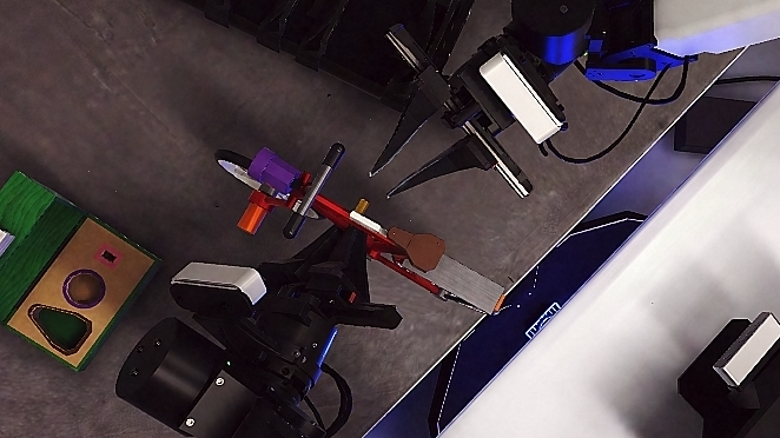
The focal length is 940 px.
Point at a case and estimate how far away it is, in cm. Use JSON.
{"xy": [85, 303], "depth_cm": 81.6}
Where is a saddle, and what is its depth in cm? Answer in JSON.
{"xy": [427, 258], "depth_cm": 67.9}
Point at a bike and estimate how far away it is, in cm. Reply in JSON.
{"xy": [453, 276], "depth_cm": 72.6}
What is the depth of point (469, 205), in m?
0.902
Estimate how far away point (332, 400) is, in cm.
86.6
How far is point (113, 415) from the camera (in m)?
0.827
